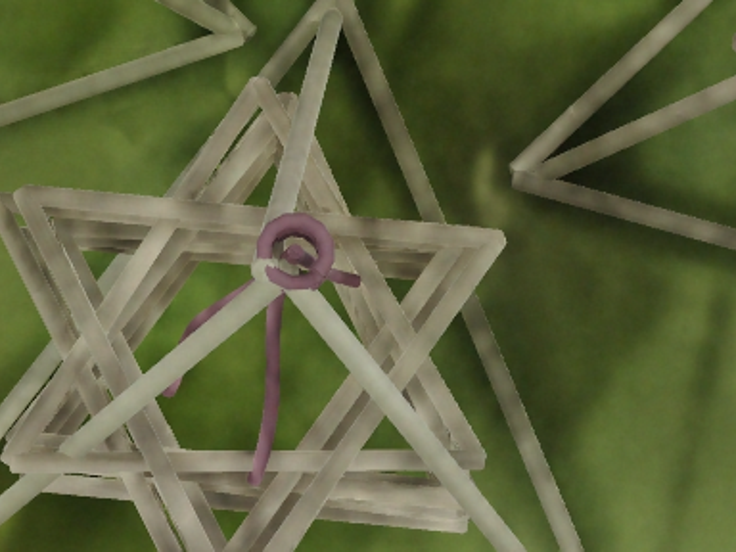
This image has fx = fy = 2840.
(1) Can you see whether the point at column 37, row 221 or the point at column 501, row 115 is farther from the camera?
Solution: The point at column 501, row 115.
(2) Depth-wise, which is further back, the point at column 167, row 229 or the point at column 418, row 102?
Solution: The point at column 418, row 102.
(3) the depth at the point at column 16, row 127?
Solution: 71.4 cm.
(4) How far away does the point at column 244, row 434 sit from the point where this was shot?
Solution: 70.3 cm.
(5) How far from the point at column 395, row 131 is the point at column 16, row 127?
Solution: 9.5 cm.
